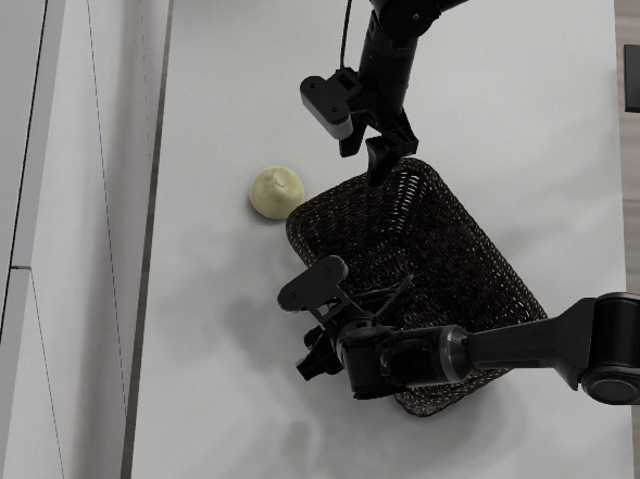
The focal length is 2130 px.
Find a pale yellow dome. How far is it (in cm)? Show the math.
Pixel: (286, 190)
Edge pixels: (256, 210), (295, 174)
Apparent size = √((295 - 256)² + (210 - 174)²) = 53 px
Real size ≈ 6.3 cm
Distance from the camera = focal length · real size / apparent size = 2130 · 6.3 / 53 = 253.2 cm
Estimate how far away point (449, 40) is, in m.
2.682
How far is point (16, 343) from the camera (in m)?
1.887
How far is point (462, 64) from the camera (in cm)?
266.5
